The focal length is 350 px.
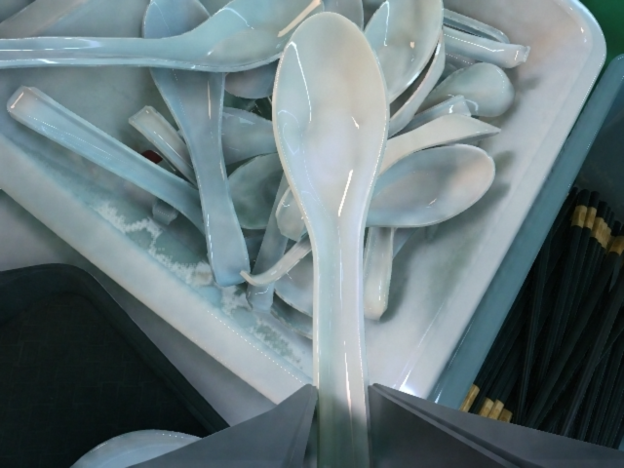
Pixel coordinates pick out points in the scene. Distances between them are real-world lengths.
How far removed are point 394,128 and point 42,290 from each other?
21.4 centimetres

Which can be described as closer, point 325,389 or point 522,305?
point 325,389

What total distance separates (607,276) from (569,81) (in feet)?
0.518

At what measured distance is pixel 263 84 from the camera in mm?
197

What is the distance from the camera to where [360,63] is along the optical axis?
122 mm

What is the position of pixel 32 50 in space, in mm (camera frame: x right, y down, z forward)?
(-108, -71, 136)

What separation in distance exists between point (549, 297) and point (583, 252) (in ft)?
0.158

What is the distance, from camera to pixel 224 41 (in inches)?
7.23

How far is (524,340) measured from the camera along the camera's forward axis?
0.251m

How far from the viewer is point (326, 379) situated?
89mm

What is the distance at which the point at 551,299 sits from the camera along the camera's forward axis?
265mm

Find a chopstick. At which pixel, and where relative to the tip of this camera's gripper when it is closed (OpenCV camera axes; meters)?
[581,245], offset (0.205, -0.032, 0.190)

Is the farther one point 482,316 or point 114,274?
point 482,316

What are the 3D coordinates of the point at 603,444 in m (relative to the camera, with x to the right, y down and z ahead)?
(0.199, 0.143, 0.241)

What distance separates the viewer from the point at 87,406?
0.191 meters

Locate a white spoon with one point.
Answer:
(309,83)

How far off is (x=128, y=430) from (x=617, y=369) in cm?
33.2

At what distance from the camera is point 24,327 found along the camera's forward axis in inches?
7.63

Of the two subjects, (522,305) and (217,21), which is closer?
(217,21)
